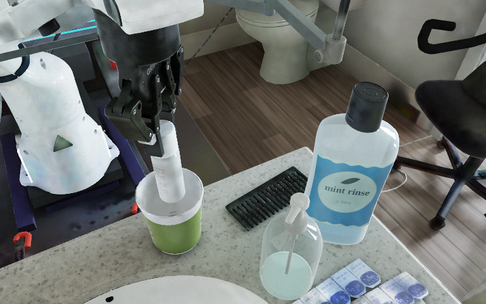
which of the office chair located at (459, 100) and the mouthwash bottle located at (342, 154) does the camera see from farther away The office chair.
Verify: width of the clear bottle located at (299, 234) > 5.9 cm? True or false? True.
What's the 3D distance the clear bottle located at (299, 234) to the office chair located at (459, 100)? ~140.4 cm.
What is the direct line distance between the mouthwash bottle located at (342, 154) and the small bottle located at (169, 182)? ~21.7 cm.
